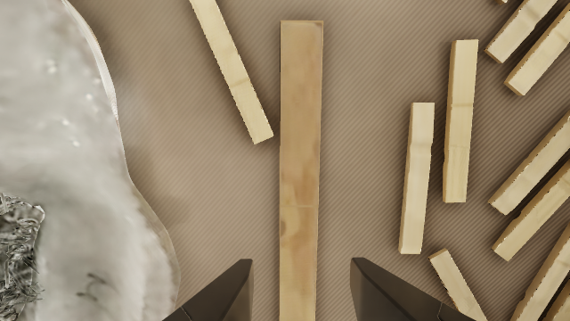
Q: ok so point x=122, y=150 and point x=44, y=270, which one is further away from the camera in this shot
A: point x=44, y=270
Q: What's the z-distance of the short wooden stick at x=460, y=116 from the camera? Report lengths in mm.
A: 151 mm
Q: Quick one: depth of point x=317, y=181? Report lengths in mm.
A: 159 mm
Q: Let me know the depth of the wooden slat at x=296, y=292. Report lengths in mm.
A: 170 mm
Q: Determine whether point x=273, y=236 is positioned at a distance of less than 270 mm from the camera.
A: yes
